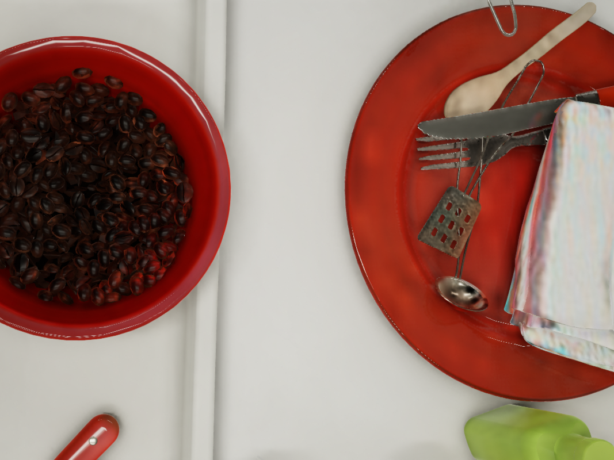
Are the camera and the red handled utensil @ (102,429) separated by more than 42 in? Answer yes or no.

no

What's the depth of the metal slotted turner @ (469,209) in this frame? Use inches. Answer in a sentence.

Its depth is about 21.7 in.

I'd like the distance from the camera to the spot at pixel (555,122). Use inches. Tell me briefly.

Depth: 21.3 in.

Measure how far the metal slotted turner @ (469,209) and the red handled utensil @ (102,429) are from each other. Use inches. Tell me briefly.

approx 10.5 in

Give the 3D distance separating the spot at pixel (325,301) and the small steel ladle @ (464,291). Use inches. Tell me briefly.

~3.6 in

